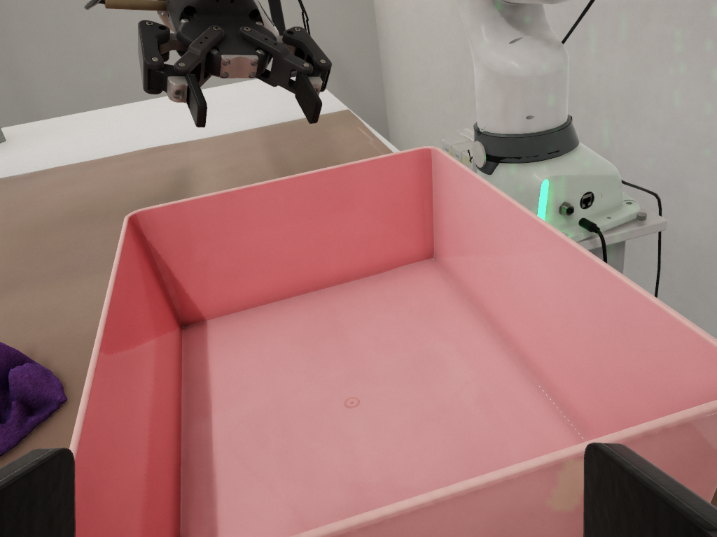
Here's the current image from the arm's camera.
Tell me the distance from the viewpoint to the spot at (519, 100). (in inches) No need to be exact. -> 27
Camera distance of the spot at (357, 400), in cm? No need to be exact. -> 37
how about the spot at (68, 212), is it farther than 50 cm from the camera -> yes
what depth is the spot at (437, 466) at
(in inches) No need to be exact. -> 12
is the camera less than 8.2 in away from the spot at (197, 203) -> no
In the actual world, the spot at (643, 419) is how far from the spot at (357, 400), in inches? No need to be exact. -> 6
